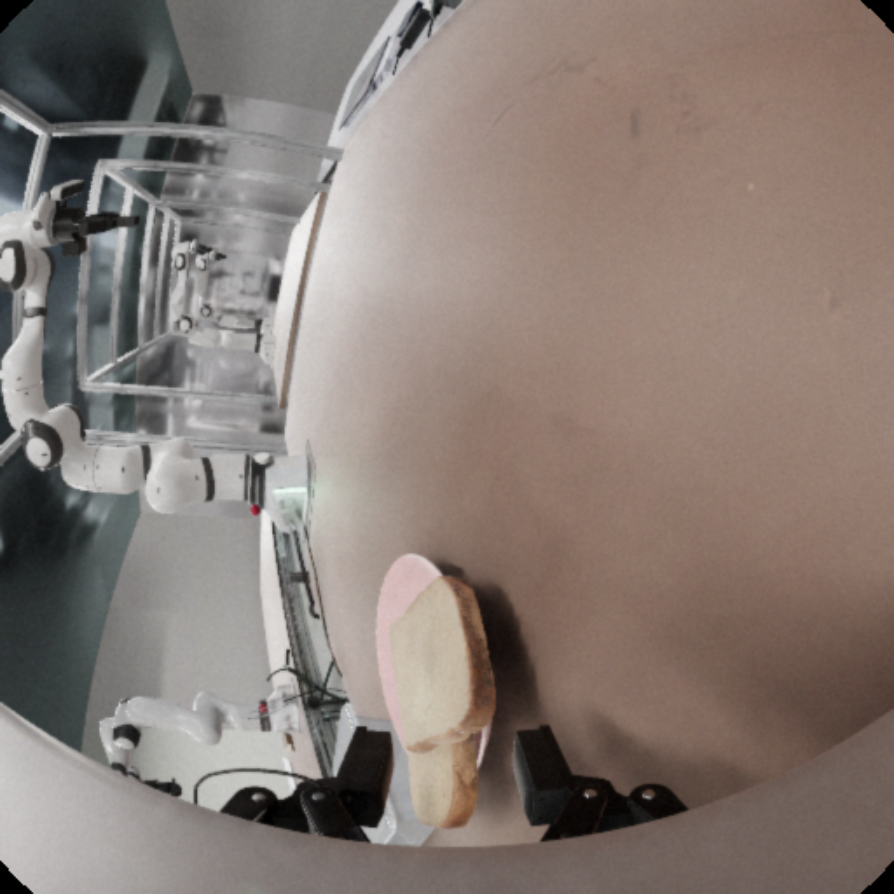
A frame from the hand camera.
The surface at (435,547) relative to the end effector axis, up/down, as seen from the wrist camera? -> 7.6 cm up
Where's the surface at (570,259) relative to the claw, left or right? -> right
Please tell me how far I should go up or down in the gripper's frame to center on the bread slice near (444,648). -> 2.3 cm up
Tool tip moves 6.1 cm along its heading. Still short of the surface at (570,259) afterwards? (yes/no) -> no
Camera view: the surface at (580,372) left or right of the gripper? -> right
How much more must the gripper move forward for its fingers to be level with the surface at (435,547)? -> around 18.6 cm
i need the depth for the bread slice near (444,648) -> around 23.4 cm
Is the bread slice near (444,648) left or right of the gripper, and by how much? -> 0.4 cm left
